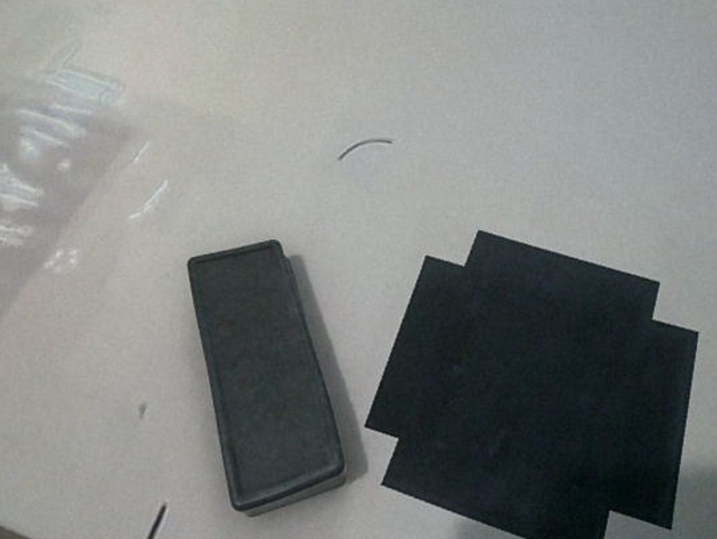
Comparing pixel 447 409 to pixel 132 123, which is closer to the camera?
pixel 447 409

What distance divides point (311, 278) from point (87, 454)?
14.0cm

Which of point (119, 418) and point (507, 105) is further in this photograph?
point (507, 105)

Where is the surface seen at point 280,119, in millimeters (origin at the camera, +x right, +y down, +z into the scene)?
(-50, -96, 402)

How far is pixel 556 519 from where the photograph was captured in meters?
0.28

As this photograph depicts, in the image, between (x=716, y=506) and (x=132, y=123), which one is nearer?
(x=716, y=506)

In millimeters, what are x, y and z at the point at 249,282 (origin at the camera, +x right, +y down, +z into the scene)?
(-55, 7, 315)

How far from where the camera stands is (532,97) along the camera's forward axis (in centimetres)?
40.2

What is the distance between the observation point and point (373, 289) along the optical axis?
339 millimetres

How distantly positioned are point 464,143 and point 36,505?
30.1cm

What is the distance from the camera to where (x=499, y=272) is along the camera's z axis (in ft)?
1.12

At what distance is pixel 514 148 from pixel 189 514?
0.893ft

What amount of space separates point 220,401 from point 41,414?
10.0 cm

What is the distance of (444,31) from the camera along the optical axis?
0.44 metres

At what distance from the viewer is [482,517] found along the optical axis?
0.28 metres

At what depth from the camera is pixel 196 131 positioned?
40.0 cm

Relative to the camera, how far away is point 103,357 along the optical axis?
326 mm
